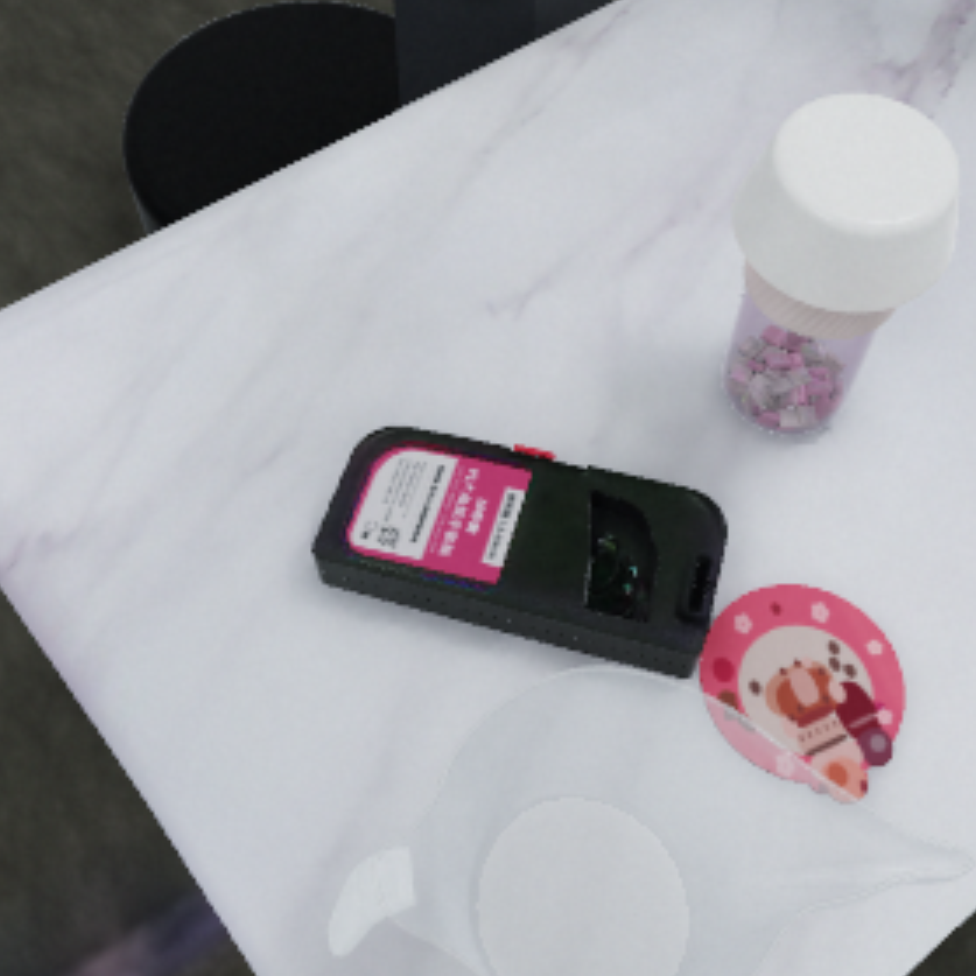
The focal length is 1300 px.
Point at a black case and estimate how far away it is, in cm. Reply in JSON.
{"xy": [634, 592], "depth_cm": 72.4}
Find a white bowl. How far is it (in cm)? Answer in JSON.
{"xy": [858, 225], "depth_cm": 62.1}
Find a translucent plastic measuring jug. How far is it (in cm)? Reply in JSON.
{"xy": [652, 809], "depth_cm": 66.8}
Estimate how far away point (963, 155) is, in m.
0.93
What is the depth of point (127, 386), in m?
0.81
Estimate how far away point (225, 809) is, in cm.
67.4
